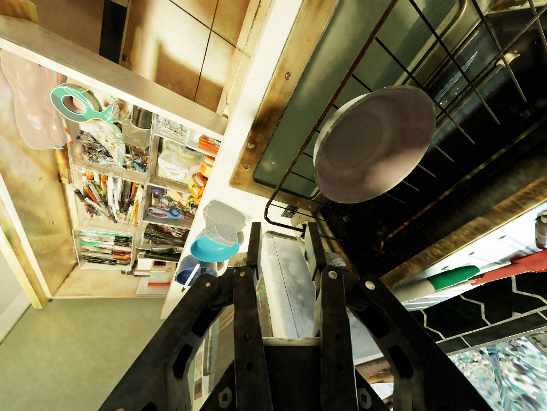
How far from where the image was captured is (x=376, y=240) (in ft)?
1.261

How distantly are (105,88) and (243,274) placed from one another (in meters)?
0.381

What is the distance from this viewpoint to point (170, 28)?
2.628 feet

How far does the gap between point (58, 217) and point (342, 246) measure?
0.784 metres

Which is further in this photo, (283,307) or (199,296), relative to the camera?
(283,307)

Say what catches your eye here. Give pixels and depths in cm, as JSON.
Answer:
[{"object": "oven wire rack", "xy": [343, 83], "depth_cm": 15.4}, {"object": "pink bowl", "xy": [366, 157], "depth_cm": 20.7}]

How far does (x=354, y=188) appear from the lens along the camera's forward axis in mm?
213

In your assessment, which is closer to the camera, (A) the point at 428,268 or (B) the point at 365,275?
(B) the point at 365,275

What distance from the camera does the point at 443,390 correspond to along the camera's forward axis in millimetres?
61

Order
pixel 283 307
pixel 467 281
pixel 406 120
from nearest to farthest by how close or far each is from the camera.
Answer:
pixel 406 120
pixel 467 281
pixel 283 307

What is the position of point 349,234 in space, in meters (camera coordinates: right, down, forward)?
(0.153, 0.059, 0.340)

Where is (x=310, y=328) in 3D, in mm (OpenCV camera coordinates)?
(70, 236, 324)

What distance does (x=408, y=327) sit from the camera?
0.247 ft

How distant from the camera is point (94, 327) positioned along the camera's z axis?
1.998 ft

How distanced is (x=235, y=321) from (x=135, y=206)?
1.993 feet

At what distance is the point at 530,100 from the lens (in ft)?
0.892

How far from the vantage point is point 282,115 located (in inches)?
9.13

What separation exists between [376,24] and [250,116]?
0.188 metres
